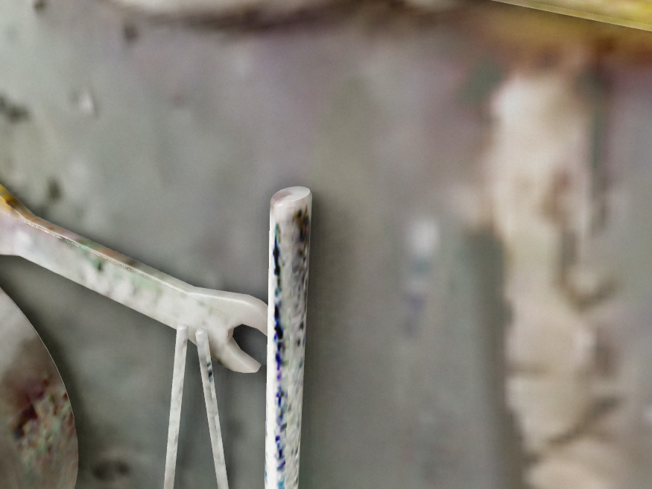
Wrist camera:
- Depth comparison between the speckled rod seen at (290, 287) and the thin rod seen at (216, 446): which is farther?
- The thin rod
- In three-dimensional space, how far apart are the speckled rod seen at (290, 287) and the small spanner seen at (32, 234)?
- 6.5 cm
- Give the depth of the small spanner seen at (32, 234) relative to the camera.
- 11.6 cm
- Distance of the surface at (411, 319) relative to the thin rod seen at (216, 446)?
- 5.7 cm
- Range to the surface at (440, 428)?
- 11.1 cm
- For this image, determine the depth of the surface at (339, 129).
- 9.5 cm
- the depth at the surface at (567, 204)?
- 9.1 cm
